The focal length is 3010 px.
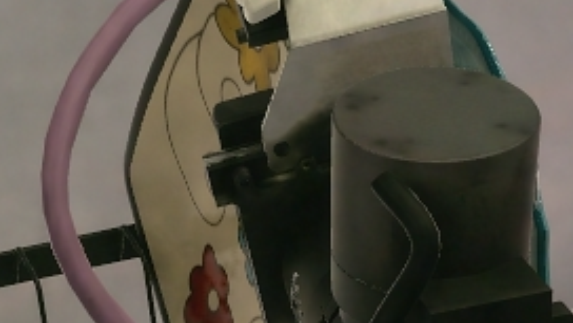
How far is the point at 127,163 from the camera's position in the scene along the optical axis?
1.24 m

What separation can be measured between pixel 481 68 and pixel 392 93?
26.4cm

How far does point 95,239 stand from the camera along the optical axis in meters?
1.23

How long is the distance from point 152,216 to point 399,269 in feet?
1.37

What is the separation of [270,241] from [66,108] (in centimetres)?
20.8

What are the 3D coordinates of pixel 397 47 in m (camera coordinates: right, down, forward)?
(0.033, -0.034, 0.894)

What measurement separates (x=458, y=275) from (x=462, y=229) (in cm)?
1.5

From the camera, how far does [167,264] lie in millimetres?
1215

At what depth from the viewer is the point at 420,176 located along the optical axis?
802 millimetres

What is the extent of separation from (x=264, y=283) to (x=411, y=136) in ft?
0.45

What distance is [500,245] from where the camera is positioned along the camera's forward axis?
819 mm

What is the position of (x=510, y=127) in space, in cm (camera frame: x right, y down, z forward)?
(6.1, -0.9, 81.6)

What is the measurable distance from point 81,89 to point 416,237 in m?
0.11

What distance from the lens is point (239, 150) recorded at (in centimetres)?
92.5

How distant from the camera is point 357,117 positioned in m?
0.82

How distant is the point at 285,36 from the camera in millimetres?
905

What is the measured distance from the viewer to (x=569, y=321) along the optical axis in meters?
0.82

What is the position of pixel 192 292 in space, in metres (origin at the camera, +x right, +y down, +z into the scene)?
(-0.037, 0.052, 1.201)
